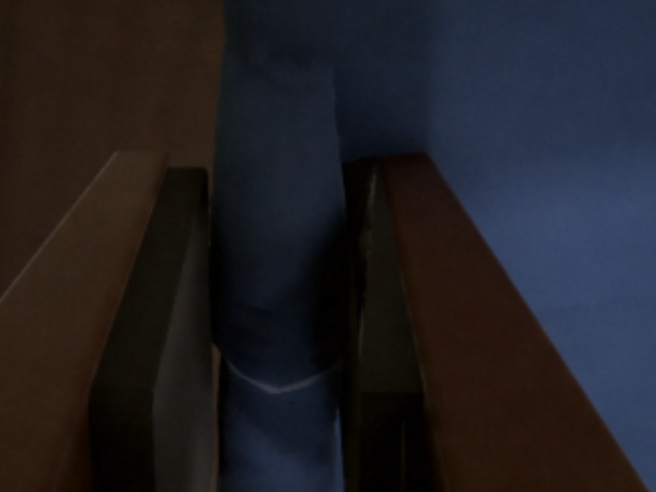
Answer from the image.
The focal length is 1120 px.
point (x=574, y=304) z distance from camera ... 0.104 metres.
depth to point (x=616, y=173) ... 0.094 metres.
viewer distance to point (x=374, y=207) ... 0.075 metres.
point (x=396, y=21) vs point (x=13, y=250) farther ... Point (x=13, y=250).
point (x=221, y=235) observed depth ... 0.076 metres.
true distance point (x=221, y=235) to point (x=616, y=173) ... 0.037 metres.
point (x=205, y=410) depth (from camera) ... 0.085 metres.
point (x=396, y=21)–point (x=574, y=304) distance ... 0.038 metres.
